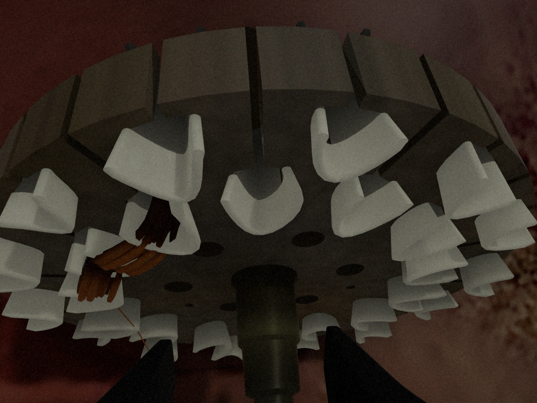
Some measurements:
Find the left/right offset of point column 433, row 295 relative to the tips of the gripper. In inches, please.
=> 2.1 in right, roughly.
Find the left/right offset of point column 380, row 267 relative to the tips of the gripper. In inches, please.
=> 1.5 in right, roughly.
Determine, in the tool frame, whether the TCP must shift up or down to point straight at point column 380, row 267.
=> You'd move up.
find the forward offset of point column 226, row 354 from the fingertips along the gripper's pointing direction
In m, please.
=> That'd be 0.038 m.
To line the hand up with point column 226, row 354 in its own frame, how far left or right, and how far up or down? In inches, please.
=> You'd move 0.4 in left and 1.5 in down.
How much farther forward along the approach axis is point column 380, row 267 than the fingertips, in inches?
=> Still 0.6 in.
